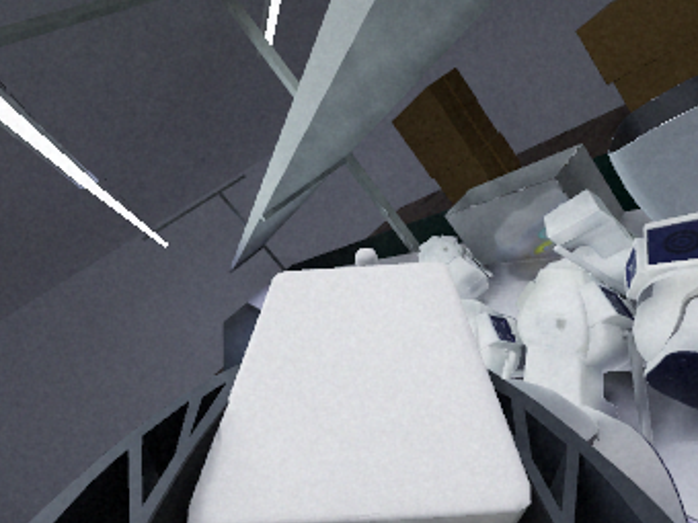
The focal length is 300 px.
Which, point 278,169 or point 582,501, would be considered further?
point 278,169

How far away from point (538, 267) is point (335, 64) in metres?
0.58

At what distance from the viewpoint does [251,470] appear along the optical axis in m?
0.07

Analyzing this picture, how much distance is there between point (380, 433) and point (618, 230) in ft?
1.51

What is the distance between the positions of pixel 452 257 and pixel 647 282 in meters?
0.43

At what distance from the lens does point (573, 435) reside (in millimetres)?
70

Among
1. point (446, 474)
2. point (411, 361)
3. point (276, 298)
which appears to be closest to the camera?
point (446, 474)

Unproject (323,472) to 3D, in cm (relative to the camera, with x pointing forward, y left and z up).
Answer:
(6.8, 0.5, -4.4)

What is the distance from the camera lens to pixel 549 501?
59 millimetres

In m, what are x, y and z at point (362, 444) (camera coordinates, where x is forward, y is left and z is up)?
(0.071, -0.004, -0.040)

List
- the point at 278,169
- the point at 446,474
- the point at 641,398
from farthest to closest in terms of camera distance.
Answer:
the point at 278,169
the point at 641,398
the point at 446,474

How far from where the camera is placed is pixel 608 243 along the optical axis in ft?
1.26

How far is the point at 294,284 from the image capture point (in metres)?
0.12

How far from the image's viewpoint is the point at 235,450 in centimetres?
7.4

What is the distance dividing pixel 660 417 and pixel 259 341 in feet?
1.42

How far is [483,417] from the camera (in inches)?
2.79

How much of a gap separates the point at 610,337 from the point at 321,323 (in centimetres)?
34.1

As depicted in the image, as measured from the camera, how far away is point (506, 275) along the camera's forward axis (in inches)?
27.59

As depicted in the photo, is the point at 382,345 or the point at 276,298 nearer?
the point at 382,345

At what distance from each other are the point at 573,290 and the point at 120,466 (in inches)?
15.29

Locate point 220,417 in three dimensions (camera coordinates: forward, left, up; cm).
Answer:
(8.0, 3.1, -3.8)

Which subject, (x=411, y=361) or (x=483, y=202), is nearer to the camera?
(x=411, y=361)

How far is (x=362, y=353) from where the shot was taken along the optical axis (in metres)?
0.09
